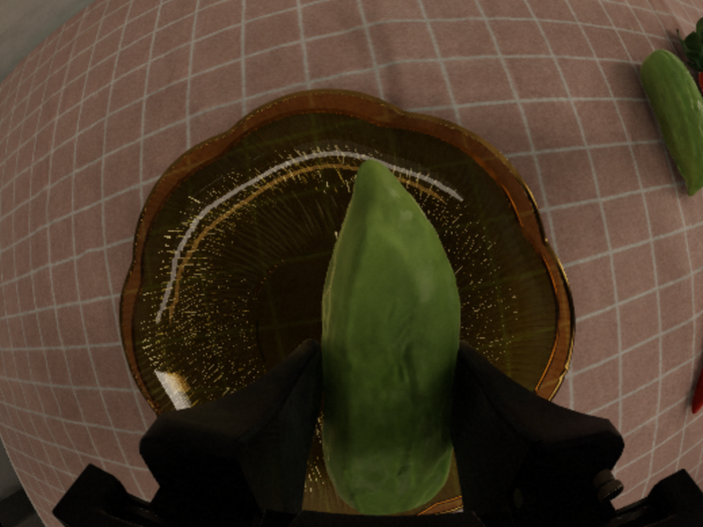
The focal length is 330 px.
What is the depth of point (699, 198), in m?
0.198
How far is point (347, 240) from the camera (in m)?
0.102
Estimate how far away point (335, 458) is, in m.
0.089
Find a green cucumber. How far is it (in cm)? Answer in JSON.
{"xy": [392, 351], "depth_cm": 8.9}
